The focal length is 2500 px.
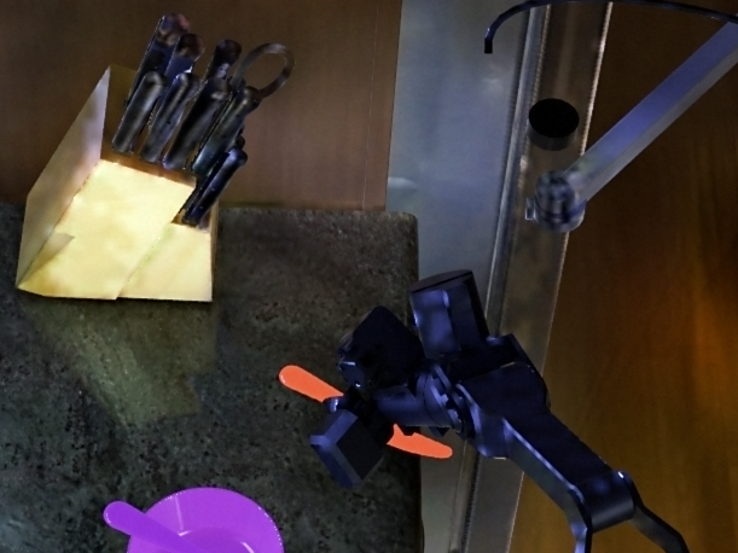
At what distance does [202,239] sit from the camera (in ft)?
7.343

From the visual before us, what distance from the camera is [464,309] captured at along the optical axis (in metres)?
2.064

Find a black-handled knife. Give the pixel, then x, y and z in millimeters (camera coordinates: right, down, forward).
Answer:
[181,149], at (-161, -109, 2143)

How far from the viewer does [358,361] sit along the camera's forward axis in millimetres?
2112

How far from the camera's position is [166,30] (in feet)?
6.859

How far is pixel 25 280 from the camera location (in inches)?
90.32

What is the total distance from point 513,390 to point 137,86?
0.430 metres

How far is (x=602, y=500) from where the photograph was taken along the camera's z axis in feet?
6.134

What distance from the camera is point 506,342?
2078mm

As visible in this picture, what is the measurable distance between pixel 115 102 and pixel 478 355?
15.69 inches

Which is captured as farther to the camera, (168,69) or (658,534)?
(168,69)

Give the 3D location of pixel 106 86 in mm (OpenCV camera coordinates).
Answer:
(-230, -167, 2191)

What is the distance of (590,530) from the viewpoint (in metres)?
1.861

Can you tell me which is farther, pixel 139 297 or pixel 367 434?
pixel 139 297

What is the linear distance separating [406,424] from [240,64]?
343 millimetres

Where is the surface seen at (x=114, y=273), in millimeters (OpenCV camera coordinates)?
(-233, -3, 2281)

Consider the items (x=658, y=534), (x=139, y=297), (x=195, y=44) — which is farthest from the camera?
(x=139, y=297)

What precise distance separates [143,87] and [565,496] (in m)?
0.505
